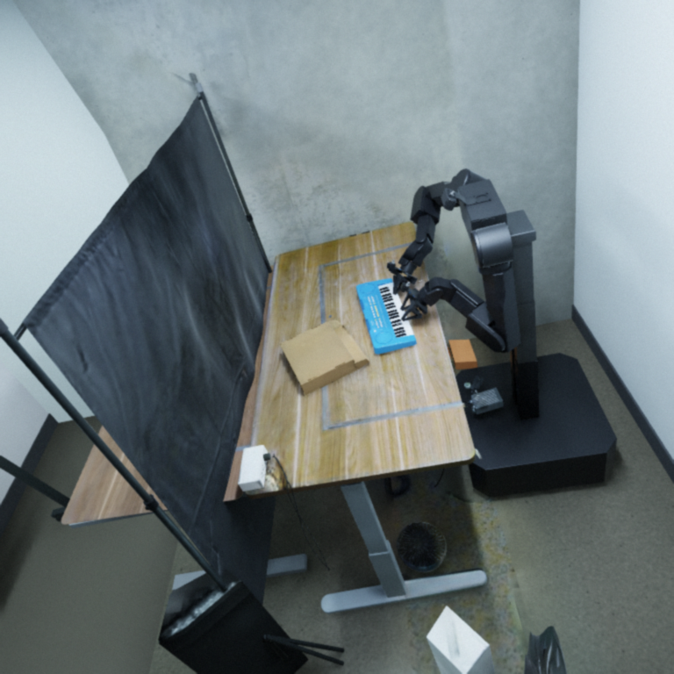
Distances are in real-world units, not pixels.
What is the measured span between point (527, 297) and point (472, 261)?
0.960m

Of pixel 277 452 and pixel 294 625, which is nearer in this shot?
pixel 277 452

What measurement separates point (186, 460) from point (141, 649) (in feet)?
4.192

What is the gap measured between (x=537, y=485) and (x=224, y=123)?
2126 millimetres

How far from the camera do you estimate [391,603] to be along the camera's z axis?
213.5 cm

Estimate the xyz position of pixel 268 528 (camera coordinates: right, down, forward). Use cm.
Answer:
(-27.3, 76.0, 207.2)

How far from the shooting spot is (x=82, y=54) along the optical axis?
2189 mm

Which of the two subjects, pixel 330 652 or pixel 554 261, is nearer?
pixel 330 652

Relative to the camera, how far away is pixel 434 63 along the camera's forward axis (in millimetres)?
2220

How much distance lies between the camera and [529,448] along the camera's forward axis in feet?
7.268

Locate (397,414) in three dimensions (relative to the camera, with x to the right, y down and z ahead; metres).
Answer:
(0.199, 0.258, 1.734)

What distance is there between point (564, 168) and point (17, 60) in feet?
8.137

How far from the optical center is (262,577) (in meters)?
1.936

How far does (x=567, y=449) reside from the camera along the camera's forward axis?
2.166 metres

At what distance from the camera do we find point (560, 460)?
2.146 meters

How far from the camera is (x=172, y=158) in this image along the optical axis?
185.0cm

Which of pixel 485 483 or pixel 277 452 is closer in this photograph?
pixel 277 452
